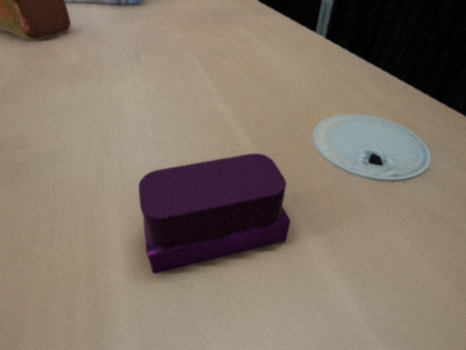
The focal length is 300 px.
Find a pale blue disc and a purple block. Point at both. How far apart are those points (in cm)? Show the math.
Pale blue disc: pixel (358, 141), depth: about 20.4 cm
Purple block: pixel (248, 191), depth: about 12.2 cm
Offset in the image plane: about 8.6 cm
Depth offset = 20.4 - 12.2 = 8.2 cm
Straight-line distance = sqrt(offset in the image plane^2 + depth offset^2) = sqrt(8.6^2 + 8.2^2) = 11.9 cm
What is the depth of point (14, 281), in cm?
12.7
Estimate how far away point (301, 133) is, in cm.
21.5
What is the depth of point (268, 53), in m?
0.337
